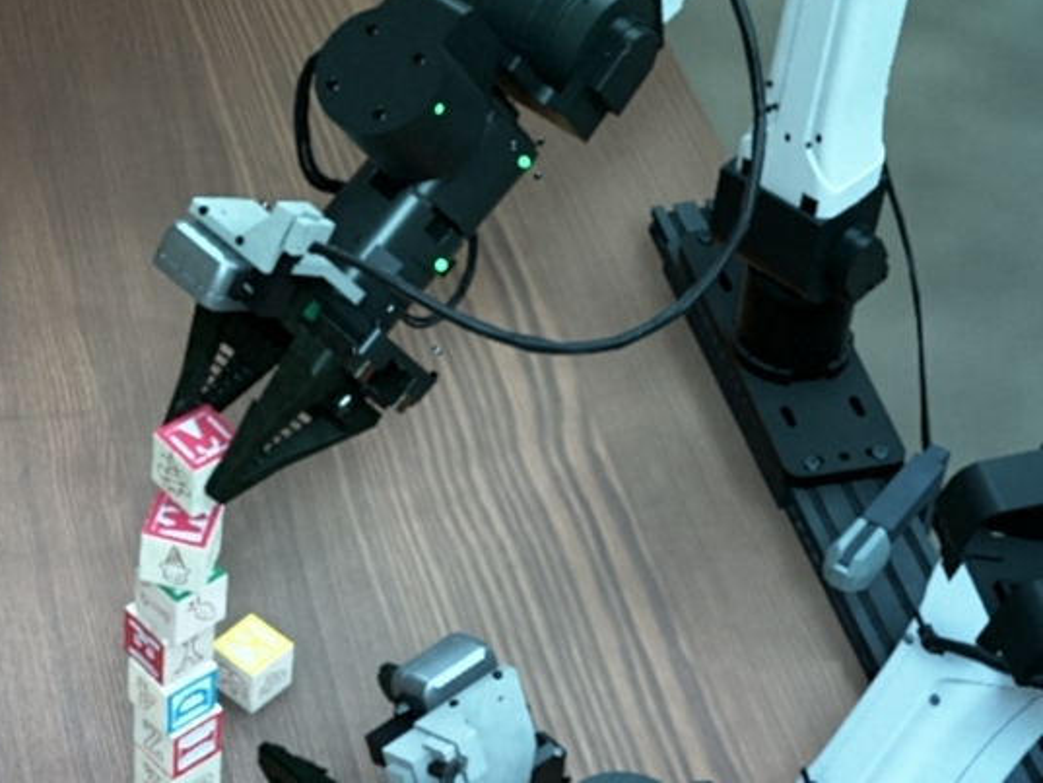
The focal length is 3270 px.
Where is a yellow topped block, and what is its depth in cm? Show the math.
Location: (255, 682)
Edges: (227, 632), (275, 693)
Size in pixels = √((275 − 227)² + (693 − 632)²) = 78 px
Actual size ≈ 4.1 cm
Distance = focal length × actual size / size in pixels = 3270 × 4.1 / 78 = 171.9 cm
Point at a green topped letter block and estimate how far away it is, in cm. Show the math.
Location: (202, 609)
Edges: (134, 605), (225, 605)
Size in pixels = 225 − 134 = 91 px
Actual size ≈ 4.2 cm
Distance = focal length × actual size / size in pixels = 3270 × 4.2 / 91 = 150.9 cm
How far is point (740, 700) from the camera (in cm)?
168.7
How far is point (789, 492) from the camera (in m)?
1.775
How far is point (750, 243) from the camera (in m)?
1.736
